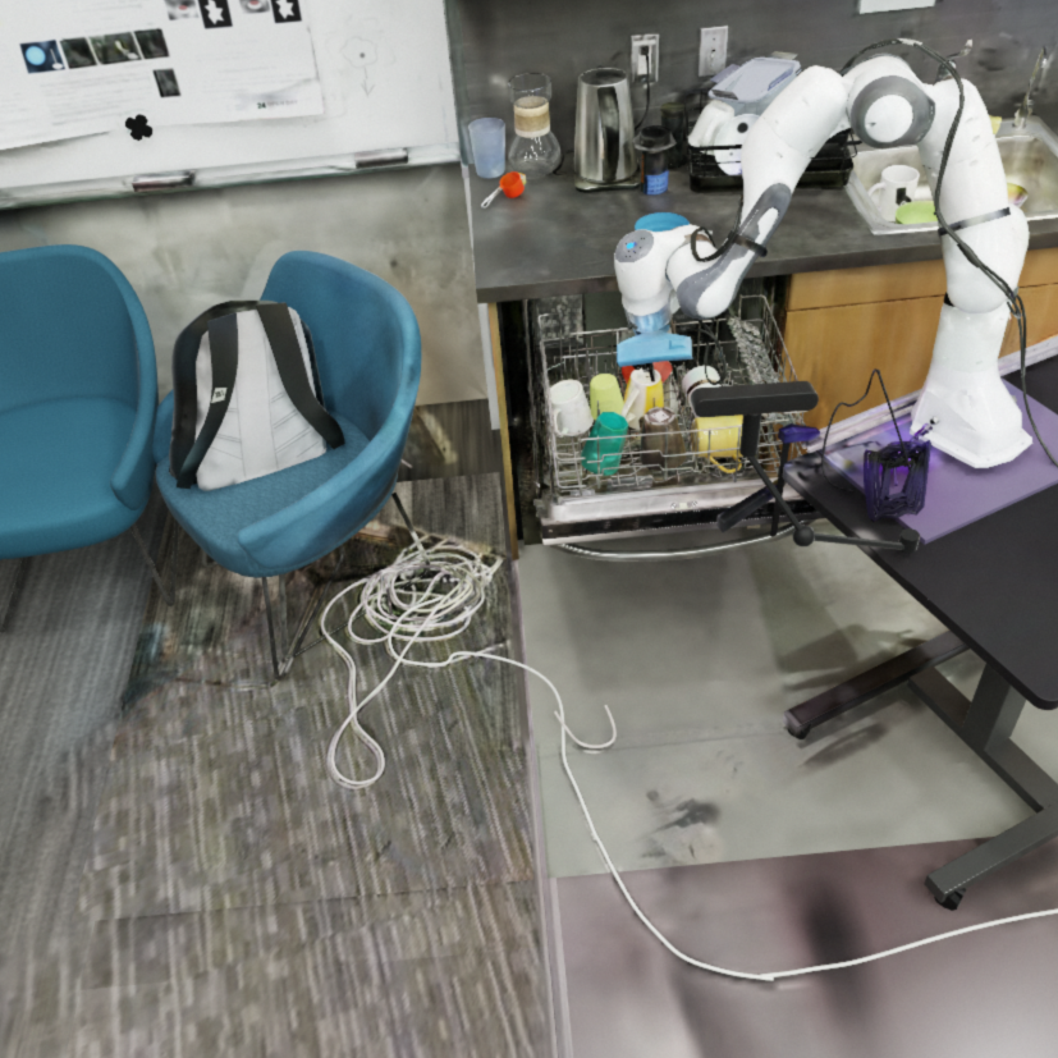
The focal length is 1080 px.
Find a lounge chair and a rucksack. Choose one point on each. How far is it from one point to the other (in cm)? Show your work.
Lounge chair: at (361, 369), depth ≈ 266.7 cm
Rucksack: at (264, 385), depth ≈ 254.6 cm
Offset across the image ≈ 22.2 cm
Depth offset = 266.7 − 254.6 = 12.1 cm
Straight-line distance = √(offset across the image² + depth offset²) = √(22.2² + 12.1²) = 25.3 cm
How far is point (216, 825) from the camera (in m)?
2.46
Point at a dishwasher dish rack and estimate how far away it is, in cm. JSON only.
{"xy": [550, 422], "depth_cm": 227.0}
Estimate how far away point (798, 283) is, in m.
2.41
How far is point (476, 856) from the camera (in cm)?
235.9
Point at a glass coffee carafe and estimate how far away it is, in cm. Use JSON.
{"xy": [540, 160], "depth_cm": 263.7}
